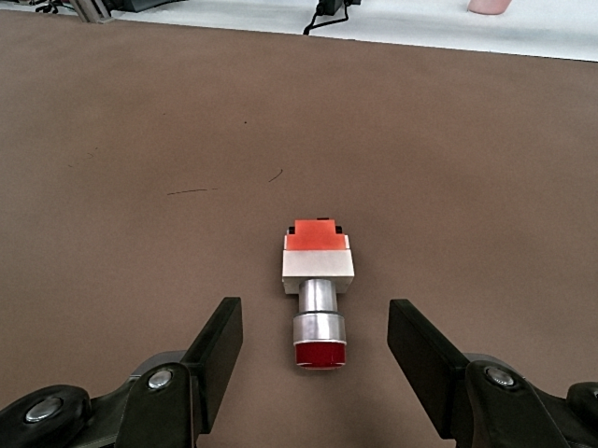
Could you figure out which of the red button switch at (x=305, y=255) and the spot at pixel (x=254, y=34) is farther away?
spot at pixel (x=254, y=34)
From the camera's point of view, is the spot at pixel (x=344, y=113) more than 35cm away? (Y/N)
N.
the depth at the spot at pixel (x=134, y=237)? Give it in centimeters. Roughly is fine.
17
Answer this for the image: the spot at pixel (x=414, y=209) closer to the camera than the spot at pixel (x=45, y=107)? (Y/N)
Y.
